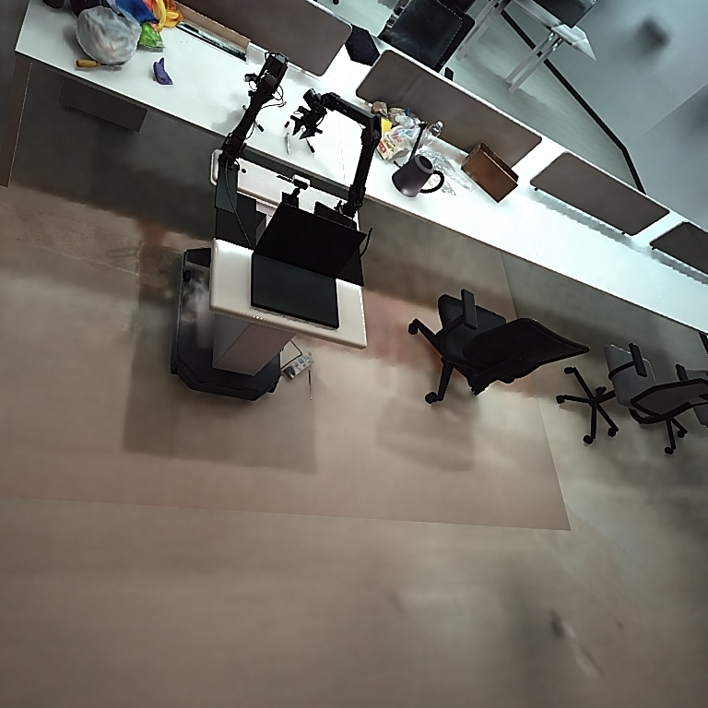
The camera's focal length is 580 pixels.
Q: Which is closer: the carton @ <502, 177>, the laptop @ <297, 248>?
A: the laptop
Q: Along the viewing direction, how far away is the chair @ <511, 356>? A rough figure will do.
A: ~3.2 m
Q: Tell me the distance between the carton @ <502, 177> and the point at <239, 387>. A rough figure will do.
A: ~2.0 m
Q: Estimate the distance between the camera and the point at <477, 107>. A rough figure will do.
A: ~3.3 m
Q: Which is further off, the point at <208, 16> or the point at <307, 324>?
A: the point at <208, 16>
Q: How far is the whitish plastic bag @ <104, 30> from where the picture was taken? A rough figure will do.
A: ~2.2 m
